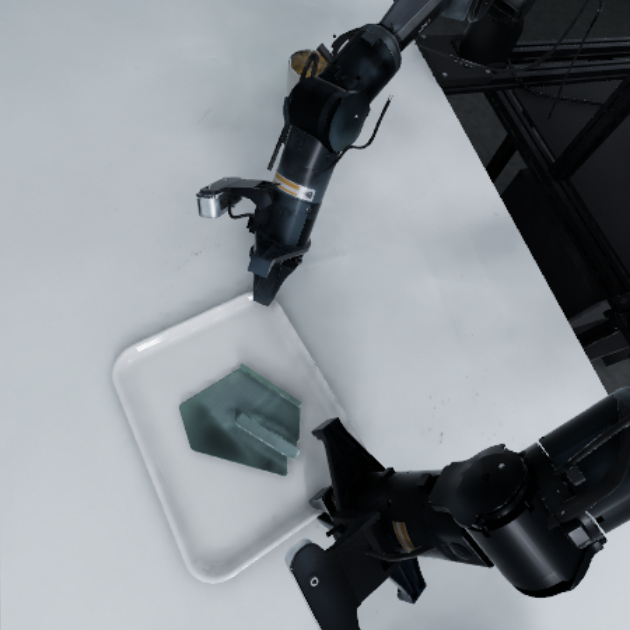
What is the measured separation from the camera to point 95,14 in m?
0.707

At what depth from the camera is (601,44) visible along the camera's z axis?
82.4 cm

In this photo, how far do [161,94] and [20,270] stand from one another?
0.332 m

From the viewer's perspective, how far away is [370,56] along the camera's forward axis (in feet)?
1.275

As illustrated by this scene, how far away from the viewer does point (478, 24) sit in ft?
2.201

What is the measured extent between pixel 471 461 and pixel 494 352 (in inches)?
12.10

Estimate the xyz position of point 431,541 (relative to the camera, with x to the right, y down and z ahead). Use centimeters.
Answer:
(7.7, 14.5, 26.6)

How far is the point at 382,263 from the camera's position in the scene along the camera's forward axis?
0.571 m

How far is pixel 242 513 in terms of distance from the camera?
0.431 meters

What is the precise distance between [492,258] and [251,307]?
35.8 cm

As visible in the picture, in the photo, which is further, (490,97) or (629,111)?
(490,97)

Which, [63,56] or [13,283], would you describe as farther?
[63,56]

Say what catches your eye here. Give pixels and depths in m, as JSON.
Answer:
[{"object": "white tray", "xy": [205, 494], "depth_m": 0.438}, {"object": "dark green scoop", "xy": [237, 401], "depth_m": 0.472}]

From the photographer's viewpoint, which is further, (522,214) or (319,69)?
(522,214)

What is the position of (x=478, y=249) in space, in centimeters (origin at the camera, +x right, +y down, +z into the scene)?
(24.9, -10.0, 59.2)

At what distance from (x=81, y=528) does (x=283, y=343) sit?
25.9 cm

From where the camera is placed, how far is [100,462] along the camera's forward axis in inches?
18.07

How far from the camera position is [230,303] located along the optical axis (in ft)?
1.699
